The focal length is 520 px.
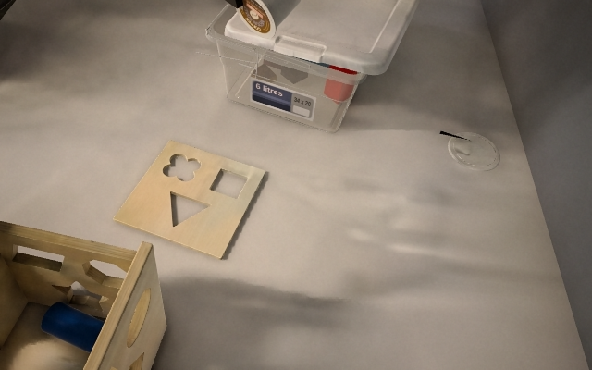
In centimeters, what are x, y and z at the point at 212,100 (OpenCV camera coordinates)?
(-11.4, -11.5, 71.0)

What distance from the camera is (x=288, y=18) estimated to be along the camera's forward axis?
655mm

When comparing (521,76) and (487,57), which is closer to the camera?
(521,76)

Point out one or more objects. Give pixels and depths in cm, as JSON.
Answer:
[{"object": "blue cylinder", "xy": [63, 321], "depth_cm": 45.6}, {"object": "wooden sorter lid board", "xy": [156, 189], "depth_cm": 59.7}, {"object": "clear plastic bin", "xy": [297, 89], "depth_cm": 65.0}]

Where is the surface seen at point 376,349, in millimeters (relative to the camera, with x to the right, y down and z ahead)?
(79, 159, 508)

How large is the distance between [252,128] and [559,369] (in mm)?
441

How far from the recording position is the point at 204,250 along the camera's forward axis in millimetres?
553

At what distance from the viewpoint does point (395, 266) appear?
572 millimetres

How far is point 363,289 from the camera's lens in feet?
1.802

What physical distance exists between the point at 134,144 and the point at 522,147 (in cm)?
51.5

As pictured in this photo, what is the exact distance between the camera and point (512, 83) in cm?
78.2

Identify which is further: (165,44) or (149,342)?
(165,44)

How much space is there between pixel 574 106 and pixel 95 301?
558mm

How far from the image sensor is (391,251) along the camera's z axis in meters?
0.584

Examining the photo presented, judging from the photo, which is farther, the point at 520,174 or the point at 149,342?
the point at 520,174

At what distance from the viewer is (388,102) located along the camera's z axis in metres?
0.750

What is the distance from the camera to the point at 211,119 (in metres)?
0.686

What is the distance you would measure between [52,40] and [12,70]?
3.17 inches
